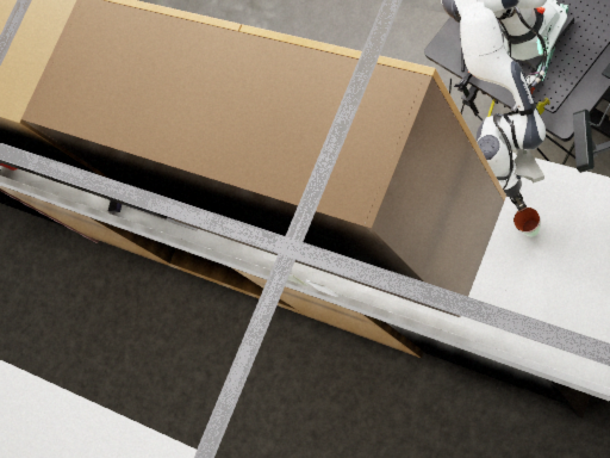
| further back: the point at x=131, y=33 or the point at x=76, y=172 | point at x=131, y=33 |
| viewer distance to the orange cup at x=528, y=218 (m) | 3.15 |
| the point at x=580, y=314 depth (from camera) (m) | 3.03 |
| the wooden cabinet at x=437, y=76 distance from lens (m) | 2.05 |
